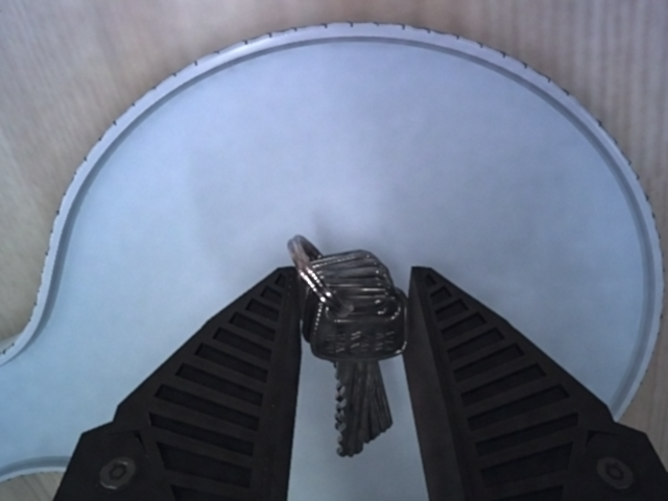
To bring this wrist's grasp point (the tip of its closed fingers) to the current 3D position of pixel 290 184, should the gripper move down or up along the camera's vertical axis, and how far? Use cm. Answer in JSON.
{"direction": "up", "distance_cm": 3.1}

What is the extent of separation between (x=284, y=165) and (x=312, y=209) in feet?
0.04

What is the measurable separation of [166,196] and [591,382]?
0.13 metres

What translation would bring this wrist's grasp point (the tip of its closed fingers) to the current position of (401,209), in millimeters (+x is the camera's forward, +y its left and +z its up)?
(8, -12, 25)

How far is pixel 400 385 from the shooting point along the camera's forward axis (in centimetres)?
14.2

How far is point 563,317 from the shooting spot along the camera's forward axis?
133 millimetres

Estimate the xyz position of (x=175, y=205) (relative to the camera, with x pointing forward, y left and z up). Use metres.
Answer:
(0.119, 0.039, 0.011)

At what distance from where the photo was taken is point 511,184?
11.7cm

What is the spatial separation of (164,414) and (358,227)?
2.59 inches

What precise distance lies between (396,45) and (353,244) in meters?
0.05

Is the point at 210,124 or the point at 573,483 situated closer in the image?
the point at 573,483

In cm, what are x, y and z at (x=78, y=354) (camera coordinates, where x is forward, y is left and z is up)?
(13.8, 7.4, -3.0)

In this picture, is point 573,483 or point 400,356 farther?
point 400,356

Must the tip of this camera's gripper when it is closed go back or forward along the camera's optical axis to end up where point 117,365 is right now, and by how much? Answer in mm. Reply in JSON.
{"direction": "forward", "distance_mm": 28}

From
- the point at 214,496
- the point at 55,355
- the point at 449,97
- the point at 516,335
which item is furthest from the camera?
the point at 55,355

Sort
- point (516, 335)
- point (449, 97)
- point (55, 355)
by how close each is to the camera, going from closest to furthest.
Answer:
point (516, 335)
point (449, 97)
point (55, 355)

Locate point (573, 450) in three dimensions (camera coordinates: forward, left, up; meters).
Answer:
(0.069, -0.035, -0.029)

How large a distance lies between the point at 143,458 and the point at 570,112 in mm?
108

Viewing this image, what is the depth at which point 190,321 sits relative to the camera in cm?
13.3

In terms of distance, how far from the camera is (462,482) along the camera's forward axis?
6.5 cm

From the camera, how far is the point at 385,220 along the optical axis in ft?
0.40

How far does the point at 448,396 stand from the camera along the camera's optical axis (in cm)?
7.6

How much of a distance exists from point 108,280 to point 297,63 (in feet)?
0.25

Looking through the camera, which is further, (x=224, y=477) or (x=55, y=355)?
(x=55, y=355)

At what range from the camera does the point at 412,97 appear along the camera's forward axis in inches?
4.27

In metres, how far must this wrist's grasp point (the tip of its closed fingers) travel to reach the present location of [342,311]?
0.02

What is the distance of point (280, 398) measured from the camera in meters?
0.08
